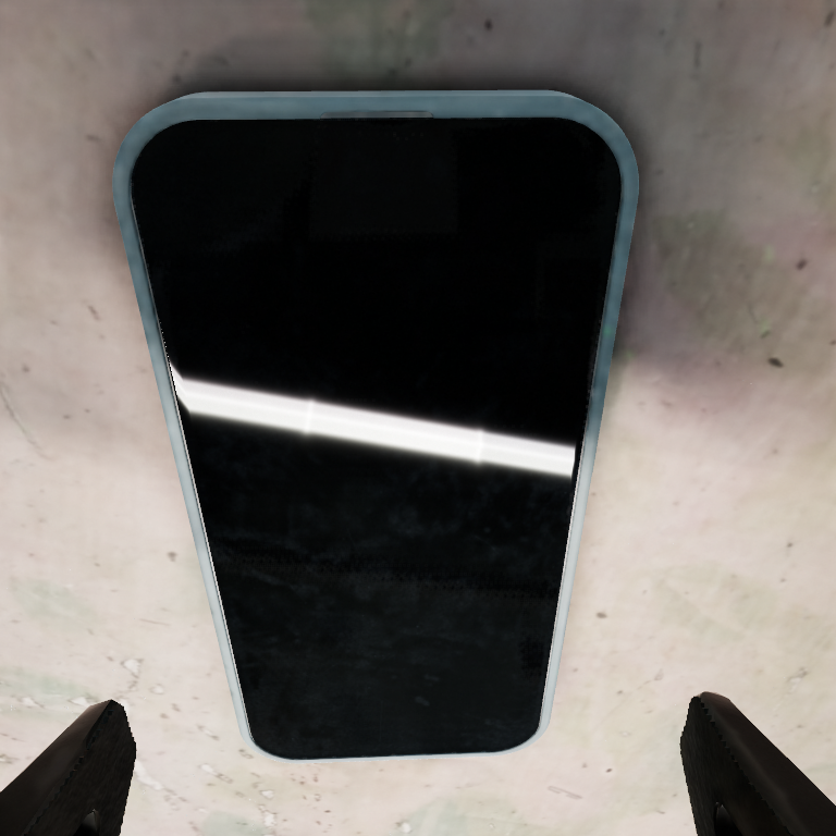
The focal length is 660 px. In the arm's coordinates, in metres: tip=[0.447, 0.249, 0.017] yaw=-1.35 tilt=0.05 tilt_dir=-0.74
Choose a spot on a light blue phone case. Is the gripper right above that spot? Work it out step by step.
Light blue phone case: at (453, 98)
Where the gripper would land: (403, 583)
Error right in the image ≈ 0.008 m
Error up in the image ≈ 0.088 m
Image right, in the arm's axes = (cos(yaw), sin(yaw)) = (cos(-1.35), sin(-1.35)) = (0.219, -0.976)
Image up, in the arm's axes = (-sin(yaw), cos(yaw)) = (0.976, 0.219)
Move = error right × image right + error up × image up = 0.008 × (0.219, -0.976) + 0.088 × (0.976, 0.219) = (0.088, 0.011) m
Target = tip + move = (0.447, 0.249) + (0.088, 0.011) = (0.535, 0.260) m
Length of the move = √(0.088² + 0.011²) = 0.089 m
Lined up (within 0.02 m)? 0.089 ≥ 0.02, so no
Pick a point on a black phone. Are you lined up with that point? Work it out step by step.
Black phone: at (440, 309)
Where the gripper would land: (403, 583)
Error right in the image ≈ 0.006 m
Error up in the image ≈ 0.059 m
Image right, in the arm's axes = (cos(yaw), sin(yaw)) = (cos(-1.35), sin(-1.35)) = (0.219, -0.976)
Image up, in the arm's axes = (-sin(yaw), cos(yaw)) = (0.976, 0.219)
Move = error right × image right + error up × image up = 0.006 × (0.219, -0.976) + 0.059 × (0.976, 0.219) = (0.059, 0.007) m
Target = tip + move = (0.447, 0.249) + (0.059, 0.007) = (0.506, 0.256) m
Length of the move = √(0.059² + 0.007²) = 0.059 m
Lined up (within 0.02 m)? 0.059 ≥ 0.02, so no
